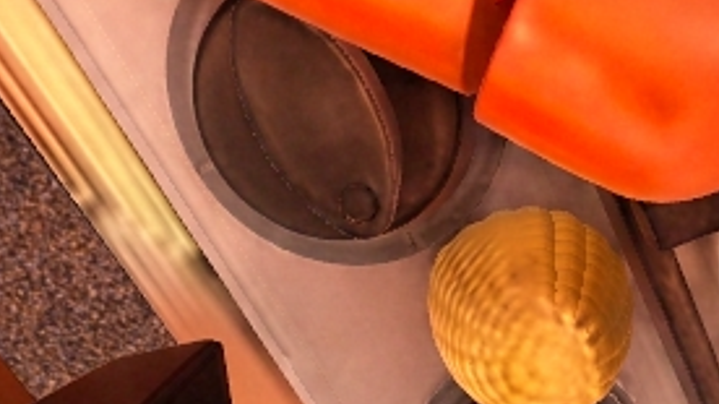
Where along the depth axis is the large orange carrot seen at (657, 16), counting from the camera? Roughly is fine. It's 0.07 m away.
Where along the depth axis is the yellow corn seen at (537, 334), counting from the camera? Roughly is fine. It's 0.10 m away.
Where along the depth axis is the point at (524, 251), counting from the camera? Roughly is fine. It's 0.11 m away.
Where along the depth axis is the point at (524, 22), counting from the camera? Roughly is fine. It's 0.08 m away.
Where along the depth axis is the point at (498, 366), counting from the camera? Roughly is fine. It's 0.10 m away.
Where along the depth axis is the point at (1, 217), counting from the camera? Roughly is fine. It's 0.77 m away.
